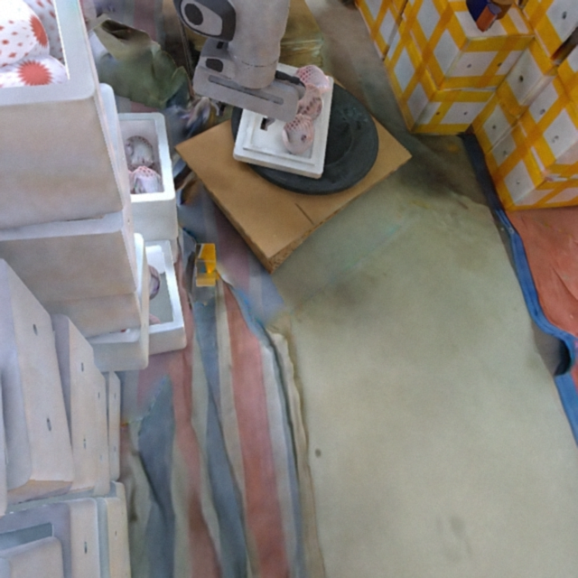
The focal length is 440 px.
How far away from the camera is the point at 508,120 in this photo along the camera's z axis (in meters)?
1.390

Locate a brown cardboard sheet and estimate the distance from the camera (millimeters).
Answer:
[258, 203], 1046 millimeters

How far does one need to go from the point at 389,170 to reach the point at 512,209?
526 millimetres

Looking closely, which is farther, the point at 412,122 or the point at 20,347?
the point at 412,122

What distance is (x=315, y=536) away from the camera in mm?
956

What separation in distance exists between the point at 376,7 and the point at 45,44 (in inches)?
59.82

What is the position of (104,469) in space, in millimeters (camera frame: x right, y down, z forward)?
(-313, 305, 747)

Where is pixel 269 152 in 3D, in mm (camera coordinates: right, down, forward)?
(-46, -325, 1048)

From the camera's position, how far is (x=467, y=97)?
1379 mm

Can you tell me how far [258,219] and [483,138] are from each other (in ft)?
3.106

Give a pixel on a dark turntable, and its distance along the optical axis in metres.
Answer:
(343, 165), 1.111 metres

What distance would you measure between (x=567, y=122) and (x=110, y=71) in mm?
1259

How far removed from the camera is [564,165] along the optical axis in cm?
123.2

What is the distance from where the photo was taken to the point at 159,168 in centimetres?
103.5

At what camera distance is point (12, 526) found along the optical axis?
18.81 inches

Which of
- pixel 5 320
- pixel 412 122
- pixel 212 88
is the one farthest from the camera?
pixel 412 122

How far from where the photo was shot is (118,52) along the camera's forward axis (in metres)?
1.251

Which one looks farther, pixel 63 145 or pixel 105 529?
pixel 105 529

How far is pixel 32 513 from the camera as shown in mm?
486
